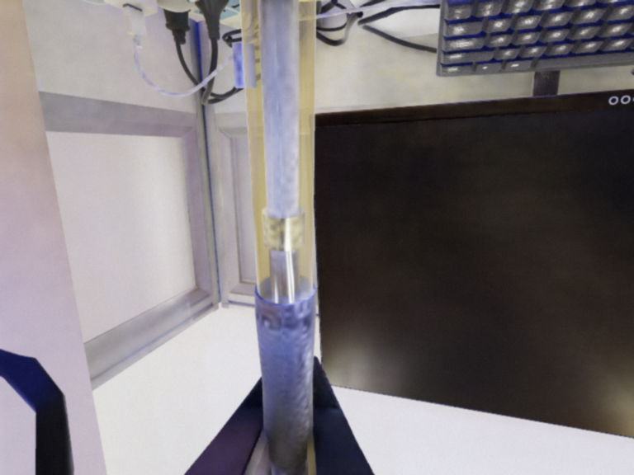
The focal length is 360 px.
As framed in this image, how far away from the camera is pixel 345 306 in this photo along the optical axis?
1.333ft

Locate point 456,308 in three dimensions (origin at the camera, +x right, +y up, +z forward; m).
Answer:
(0.143, -0.073, 0.367)

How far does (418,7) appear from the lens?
0.959 ft

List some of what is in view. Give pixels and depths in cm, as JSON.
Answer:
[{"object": "pen", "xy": [285, 137], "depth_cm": 4.8}]

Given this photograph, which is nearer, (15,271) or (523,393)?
(15,271)

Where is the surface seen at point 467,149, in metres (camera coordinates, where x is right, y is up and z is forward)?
(0.138, 0.080, 0.328)

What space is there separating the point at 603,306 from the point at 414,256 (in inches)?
6.67

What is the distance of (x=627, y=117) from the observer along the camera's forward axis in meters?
0.286

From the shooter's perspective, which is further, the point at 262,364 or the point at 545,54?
the point at 545,54

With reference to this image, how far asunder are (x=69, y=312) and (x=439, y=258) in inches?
12.30

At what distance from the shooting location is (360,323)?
406mm

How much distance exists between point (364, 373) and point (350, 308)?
8.1 centimetres

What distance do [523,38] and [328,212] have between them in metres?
0.222

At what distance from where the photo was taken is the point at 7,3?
19.2 centimetres

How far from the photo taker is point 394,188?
1.172 feet

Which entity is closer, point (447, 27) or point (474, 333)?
point (447, 27)

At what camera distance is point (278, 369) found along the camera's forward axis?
0.064 metres

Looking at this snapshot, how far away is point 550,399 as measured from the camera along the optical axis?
359mm
